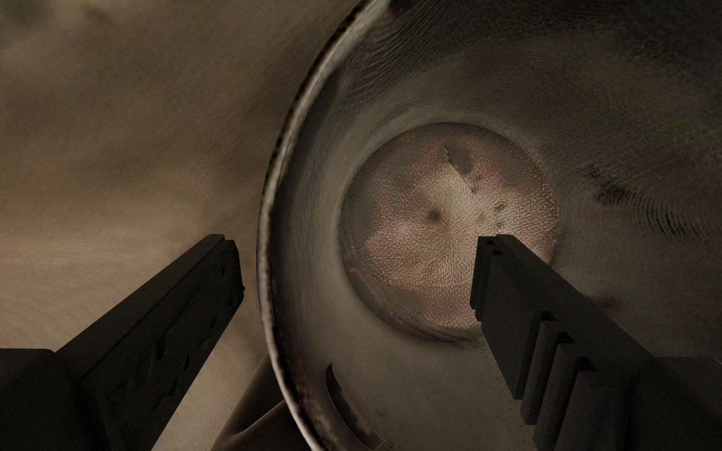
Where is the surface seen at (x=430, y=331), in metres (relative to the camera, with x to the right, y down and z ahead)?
(0.040, 0.060, 0.187)

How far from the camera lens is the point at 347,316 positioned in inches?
5.53

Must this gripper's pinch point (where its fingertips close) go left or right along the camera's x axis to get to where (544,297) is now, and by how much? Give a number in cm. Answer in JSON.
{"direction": "right", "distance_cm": 2.6}

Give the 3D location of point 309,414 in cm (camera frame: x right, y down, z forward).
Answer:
(-1.0, 3.8, 6.6)

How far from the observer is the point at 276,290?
6.6 cm

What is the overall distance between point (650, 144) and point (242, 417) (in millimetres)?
173

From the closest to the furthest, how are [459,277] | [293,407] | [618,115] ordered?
1. [293,407]
2. [618,115]
3. [459,277]

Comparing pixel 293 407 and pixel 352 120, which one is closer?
pixel 293 407

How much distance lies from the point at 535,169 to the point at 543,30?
0.312ft

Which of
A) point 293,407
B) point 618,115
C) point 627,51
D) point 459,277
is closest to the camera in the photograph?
point 293,407

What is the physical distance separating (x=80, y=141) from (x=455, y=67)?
133mm

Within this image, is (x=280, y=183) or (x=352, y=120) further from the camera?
(x=352, y=120)

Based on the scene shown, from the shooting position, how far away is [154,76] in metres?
0.104

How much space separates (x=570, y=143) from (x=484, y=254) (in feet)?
0.431

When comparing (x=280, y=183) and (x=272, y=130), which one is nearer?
(x=280, y=183)

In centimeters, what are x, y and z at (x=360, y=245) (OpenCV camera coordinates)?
(0.0, 1.1, 18.6)

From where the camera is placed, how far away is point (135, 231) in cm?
15.5

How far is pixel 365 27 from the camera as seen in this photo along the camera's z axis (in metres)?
0.068

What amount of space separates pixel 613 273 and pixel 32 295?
0.240m

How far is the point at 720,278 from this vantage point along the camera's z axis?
110 millimetres

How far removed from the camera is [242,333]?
185mm

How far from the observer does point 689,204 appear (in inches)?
4.73

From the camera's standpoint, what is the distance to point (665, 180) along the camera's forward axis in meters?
0.126

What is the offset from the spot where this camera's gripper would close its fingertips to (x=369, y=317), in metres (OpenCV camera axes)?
(0.005, 0.040, 0.107)

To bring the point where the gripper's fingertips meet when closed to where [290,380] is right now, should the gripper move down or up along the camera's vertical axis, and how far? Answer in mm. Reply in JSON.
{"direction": "down", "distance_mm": 22}

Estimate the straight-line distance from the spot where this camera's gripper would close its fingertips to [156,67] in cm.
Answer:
9.2

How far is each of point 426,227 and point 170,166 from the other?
13.0 centimetres
